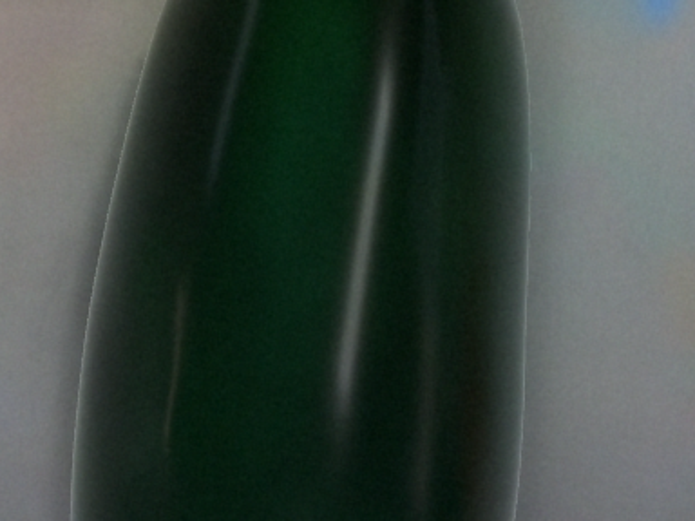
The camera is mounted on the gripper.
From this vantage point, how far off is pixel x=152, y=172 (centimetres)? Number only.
7.8
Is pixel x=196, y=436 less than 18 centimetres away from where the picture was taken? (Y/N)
Y
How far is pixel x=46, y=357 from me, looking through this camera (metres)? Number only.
0.114
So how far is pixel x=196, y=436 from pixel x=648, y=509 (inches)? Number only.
2.7
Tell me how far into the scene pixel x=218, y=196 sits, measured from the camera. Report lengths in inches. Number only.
2.9
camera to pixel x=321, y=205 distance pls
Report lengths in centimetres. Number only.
7.3
